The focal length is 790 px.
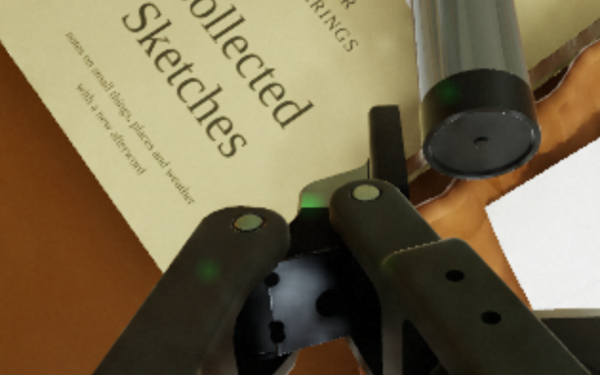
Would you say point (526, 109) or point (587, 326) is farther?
point (526, 109)

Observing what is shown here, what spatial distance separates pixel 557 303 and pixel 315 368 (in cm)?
8.3

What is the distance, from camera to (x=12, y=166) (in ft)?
0.96

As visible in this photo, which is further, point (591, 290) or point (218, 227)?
point (591, 290)

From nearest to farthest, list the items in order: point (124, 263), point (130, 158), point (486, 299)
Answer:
1. point (486, 299)
2. point (130, 158)
3. point (124, 263)

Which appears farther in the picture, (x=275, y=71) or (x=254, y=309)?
(x=275, y=71)

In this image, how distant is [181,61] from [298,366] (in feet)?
0.35

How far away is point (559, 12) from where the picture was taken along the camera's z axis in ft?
0.84

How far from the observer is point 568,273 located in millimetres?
232

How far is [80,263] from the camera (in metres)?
0.28

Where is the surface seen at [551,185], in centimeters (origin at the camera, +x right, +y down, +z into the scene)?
(7.5, -0.1, 22.9)

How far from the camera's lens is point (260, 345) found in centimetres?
12.5

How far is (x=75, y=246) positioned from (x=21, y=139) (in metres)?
0.05

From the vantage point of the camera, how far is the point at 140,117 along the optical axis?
257 millimetres

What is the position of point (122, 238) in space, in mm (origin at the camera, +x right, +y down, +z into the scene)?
(-61, 18, 281)

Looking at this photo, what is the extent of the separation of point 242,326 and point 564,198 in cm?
14.0

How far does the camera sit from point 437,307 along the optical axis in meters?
0.09

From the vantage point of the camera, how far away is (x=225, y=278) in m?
0.11

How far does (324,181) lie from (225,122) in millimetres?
118

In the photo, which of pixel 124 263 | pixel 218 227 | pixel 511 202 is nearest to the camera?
pixel 218 227

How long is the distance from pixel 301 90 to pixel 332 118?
1.4 cm

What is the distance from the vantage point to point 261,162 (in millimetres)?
250

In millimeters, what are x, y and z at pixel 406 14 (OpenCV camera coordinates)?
(36, -58, 260)
